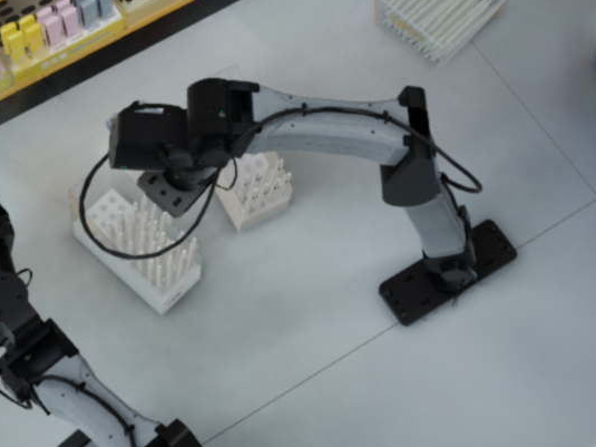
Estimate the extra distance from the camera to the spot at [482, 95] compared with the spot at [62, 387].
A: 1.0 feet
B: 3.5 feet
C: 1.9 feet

C

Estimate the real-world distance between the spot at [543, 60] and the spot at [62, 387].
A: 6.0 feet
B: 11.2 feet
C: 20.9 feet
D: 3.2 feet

D

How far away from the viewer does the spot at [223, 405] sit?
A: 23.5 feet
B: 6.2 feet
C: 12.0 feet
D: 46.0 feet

B

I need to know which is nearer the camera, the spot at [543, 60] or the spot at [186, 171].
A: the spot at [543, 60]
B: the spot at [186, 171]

B

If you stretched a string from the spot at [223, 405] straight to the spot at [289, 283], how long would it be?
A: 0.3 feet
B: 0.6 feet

B

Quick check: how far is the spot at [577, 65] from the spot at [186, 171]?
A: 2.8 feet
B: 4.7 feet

A

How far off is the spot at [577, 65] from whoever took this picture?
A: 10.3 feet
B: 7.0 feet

B

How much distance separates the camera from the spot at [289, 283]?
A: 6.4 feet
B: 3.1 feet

A

